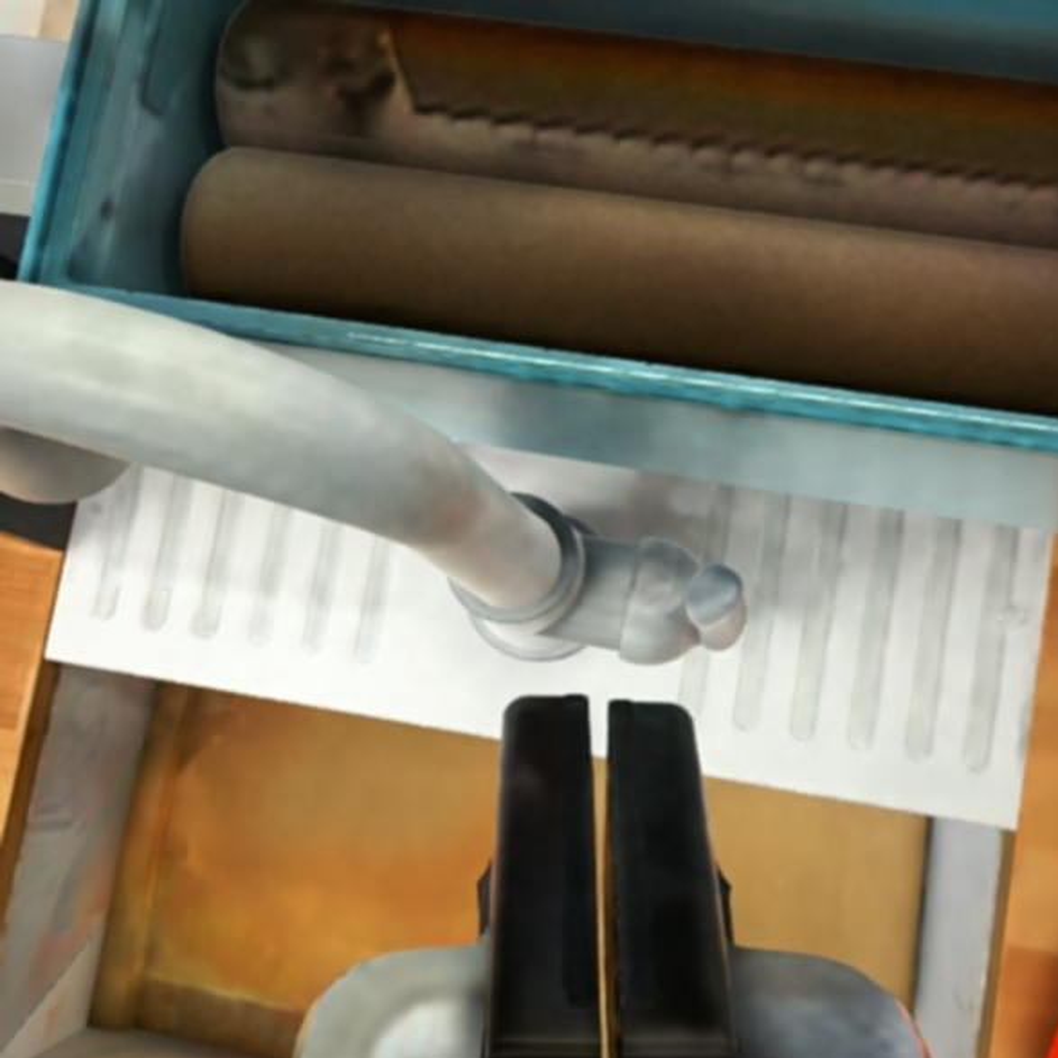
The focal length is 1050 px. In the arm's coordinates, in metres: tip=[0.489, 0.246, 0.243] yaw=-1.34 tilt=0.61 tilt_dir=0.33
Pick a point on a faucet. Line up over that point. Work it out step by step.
Faucet: pixel (193, 404)
Where the gripper would land: (637, 718)
Offset right in the image ≈ -0.054 m
Offset up in the image ≈ 0.046 m
Image right, in the arm's axes = (cos(yaw), sin(yaw)) = (cos(-1.34), sin(-1.34)) = (0.229, -0.973)
Image up, in the arm's axes = (-sin(yaw), cos(yaw)) = (0.973, 0.229)
Move = offset right × image right + offset up × image up = -0.054 × (0.229, -0.973) + 0.046 × (0.973, 0.229) = (0.032, 0.063) m
New position = tip + move = (0.489, 0.246) + (0.032, 0.063) = (0.521, 0.309) m
Distance to move = √(0.032² + 0.063²) = 0.071 m
Lined up to begin with (within 0.02 m)? 0.071 ≥ 0.02, so no
